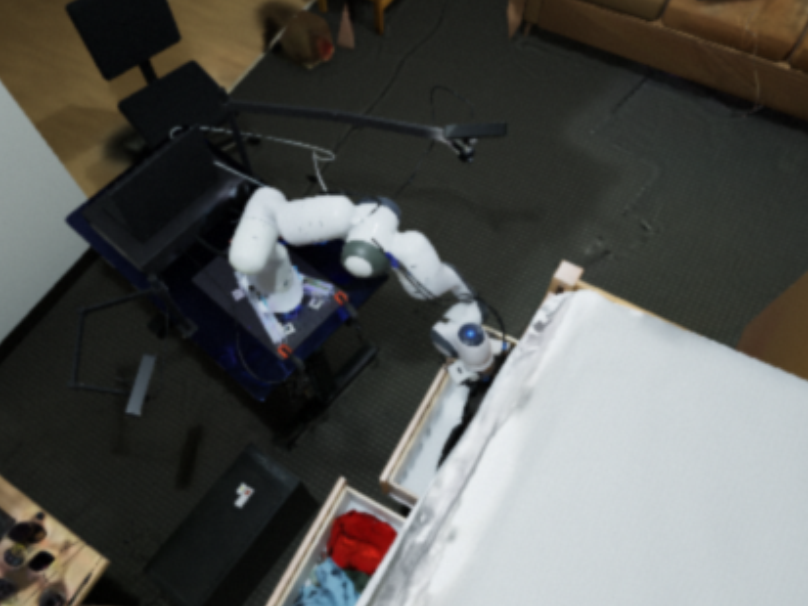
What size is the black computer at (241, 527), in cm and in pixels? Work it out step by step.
Real span ≈ 53.5 cm
Edge pixels: (178, 604), (289, 471)
Apparent span = √((289 - 178)² + (604 - 471)²) = 173 px
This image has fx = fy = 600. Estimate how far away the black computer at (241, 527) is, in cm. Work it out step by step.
Distance from the camera = focal length · real span / apparent span = 600 · 53.5 / 173 = 185.5 cm
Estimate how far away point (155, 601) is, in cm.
231.6
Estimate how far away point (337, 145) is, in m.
3.18
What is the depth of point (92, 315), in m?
2.91
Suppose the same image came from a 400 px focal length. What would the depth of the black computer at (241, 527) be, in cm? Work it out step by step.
Distance from the camera = focal length · real span / apparent span = 400 · 53.5 / 173 = 123.7 cm
